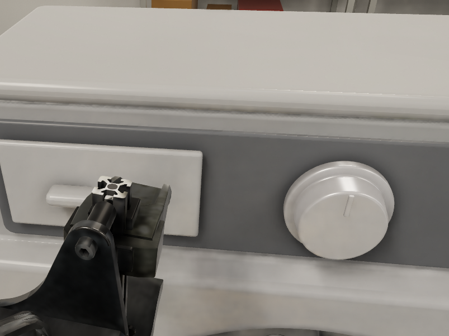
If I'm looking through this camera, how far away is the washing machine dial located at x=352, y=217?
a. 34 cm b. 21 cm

b.

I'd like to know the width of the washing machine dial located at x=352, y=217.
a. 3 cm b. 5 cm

b.

